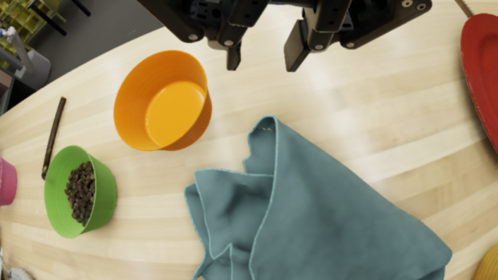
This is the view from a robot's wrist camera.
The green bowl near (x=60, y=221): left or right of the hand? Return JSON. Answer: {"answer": "left"}
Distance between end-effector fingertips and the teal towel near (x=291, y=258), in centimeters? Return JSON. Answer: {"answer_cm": 15.1}
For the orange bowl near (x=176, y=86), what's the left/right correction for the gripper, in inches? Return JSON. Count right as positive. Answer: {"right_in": -3.4}
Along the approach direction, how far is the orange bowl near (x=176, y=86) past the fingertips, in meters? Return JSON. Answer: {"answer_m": 0.127}
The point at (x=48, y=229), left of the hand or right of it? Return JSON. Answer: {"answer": "left"}
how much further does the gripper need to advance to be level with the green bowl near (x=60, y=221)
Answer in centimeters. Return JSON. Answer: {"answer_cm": 11.4}
